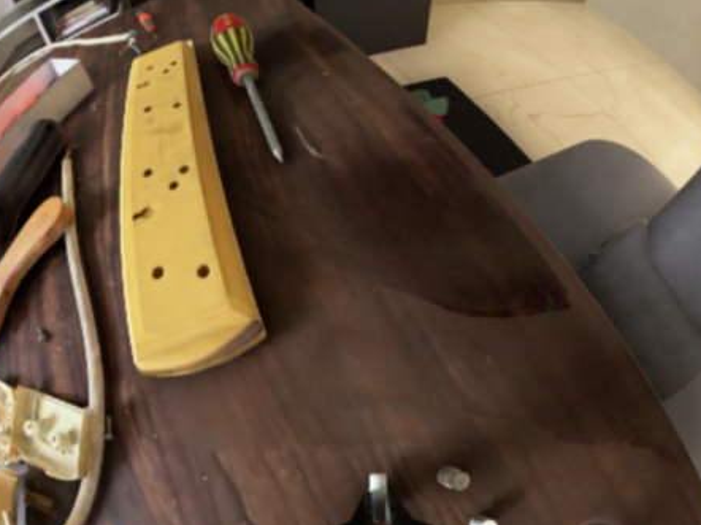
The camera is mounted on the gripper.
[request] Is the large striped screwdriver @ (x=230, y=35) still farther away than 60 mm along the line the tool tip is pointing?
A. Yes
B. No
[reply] A.
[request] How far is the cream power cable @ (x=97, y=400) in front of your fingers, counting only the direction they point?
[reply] 0.7 cm
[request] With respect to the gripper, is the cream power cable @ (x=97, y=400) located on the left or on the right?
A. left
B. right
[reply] A.
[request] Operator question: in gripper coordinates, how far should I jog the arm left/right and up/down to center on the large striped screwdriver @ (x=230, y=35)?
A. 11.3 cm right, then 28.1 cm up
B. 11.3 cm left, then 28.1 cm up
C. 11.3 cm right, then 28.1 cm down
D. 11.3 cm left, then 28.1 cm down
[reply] B.
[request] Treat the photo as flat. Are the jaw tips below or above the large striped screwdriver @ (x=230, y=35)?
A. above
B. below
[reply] B.
